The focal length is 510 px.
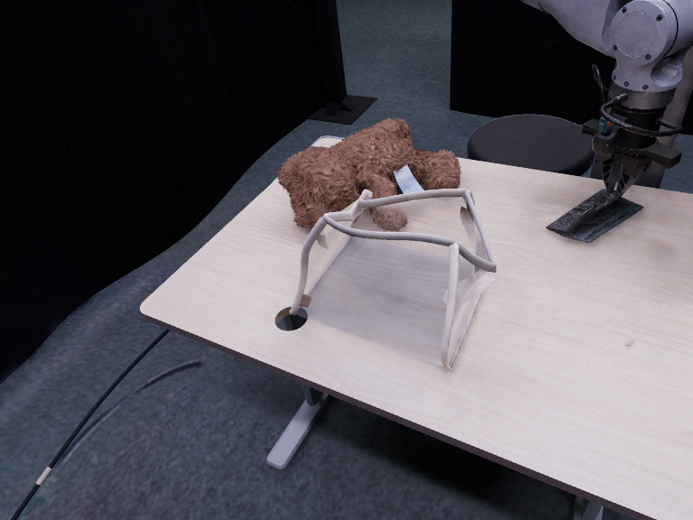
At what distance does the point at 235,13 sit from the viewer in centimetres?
206.2

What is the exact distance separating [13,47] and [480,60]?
5.979ft

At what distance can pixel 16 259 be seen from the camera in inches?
60.50

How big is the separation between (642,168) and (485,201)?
0.836ft

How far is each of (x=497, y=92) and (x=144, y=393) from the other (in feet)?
6.423

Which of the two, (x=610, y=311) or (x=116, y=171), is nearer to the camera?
(x=610, y=311)

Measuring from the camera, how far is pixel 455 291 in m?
0.555

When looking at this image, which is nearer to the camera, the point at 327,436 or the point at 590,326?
the point at 590,326

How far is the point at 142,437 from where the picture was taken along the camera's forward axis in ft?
4.396

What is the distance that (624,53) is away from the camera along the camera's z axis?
0.640m

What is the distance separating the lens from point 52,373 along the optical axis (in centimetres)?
154.4

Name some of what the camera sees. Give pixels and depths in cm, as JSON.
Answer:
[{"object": "clear bag", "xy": [418, 267], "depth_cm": 57.5}, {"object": "grey folded cloth", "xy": [609, 215], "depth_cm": 84.4}]

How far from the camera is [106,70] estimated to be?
5.179ft

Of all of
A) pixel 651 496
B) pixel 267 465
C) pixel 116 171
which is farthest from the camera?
pixel 116 171

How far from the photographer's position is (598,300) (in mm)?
718

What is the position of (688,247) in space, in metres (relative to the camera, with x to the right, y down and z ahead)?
(0.519, -0.019, 0.777)

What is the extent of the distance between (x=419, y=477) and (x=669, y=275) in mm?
713

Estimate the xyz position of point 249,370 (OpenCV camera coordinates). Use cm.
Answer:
(-27.8, 31.7, 146.7)
